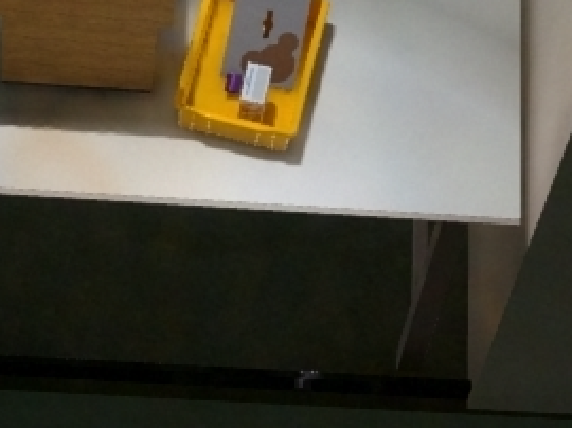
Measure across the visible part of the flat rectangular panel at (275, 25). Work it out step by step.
True size ≈ 11.0 cm
Edge pixels: (231, 17), (304, 31)
Size in the image = √((304 - 231)² + (31 - 17)²) = 74 px
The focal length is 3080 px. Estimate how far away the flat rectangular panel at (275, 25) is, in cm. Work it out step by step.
Depth = focal length × true size / size in the image = 3080 × 11.0 / 74 = 457.8 cm
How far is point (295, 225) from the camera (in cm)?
525.6
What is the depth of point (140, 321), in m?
5.133
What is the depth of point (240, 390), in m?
5.101
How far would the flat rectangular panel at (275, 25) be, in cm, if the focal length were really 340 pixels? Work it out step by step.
Depth = focal length × true size / size in the image = 340 × 11.0 / 74 = 50.5 cm
